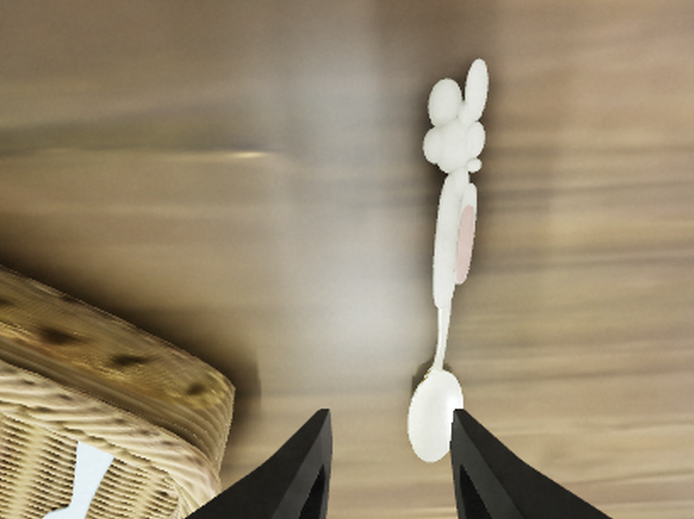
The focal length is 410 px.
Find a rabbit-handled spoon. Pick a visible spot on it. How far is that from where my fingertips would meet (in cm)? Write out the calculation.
Where the fingertips would meet: at (391, 427), depth ≈ 11.4 cm
Rabbit-handled spoon: at (431, 433), depth ≈ 22.4 cm
Ahead = object depth − fingertip depth = 22.4 − 11.4 = 11.0 cm
Right of the fingertips ≈ 2.3 cm
Down from the fingertips ≈ 3.3 cm
Distance = √(ahead² + right² + down²) = √(11.0² + 2.3² + 3.3²) = 11.7 cm
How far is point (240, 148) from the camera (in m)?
0.17
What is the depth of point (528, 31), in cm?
14.9
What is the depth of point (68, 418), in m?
0.14
